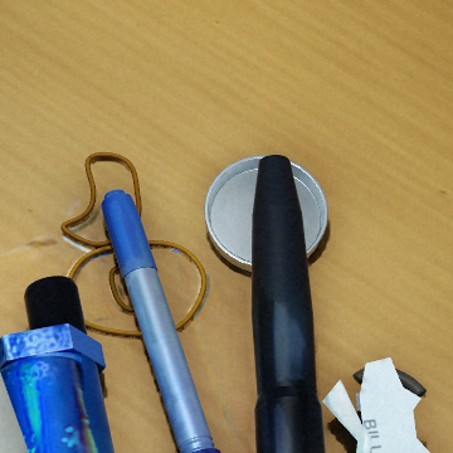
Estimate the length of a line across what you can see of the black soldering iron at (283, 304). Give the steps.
Physical size ≈ 1.8 cm
Endpoints: (251, 306), (311, 303)
Size in the image = sqrt((311 - 251)^2 + (306 - 303)^2) = 60 px
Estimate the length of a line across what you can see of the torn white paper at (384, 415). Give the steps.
Physical size ≈ 2.3 cm
Endpoints: (354, 436), (416, 395)
Size in the image = sqrt((416 - 354)^2 + (436 - 395)^2) = 74 px
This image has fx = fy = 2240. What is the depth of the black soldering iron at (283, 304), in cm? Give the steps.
Depth = focal length * physical size / size in the image = 2240 * 1.8 / 60 = 67.2 cm
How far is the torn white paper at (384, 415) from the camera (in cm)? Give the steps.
Depth = focal length * physical size / size in the image = 2240 * 2.3 / 74 = 69.6 cm
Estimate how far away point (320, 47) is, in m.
0.77
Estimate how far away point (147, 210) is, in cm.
72.5
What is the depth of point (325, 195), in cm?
73.3
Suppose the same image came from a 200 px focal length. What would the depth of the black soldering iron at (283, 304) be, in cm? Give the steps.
Depth = focal length * physical size / size in the image = 200 * 1.8 / 60 = 6.0 cm
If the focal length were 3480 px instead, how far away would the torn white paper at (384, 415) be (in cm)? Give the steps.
Depth = focal length * physical size / size in the image = 3480 * 2.3 / 74 = 108.2 cm
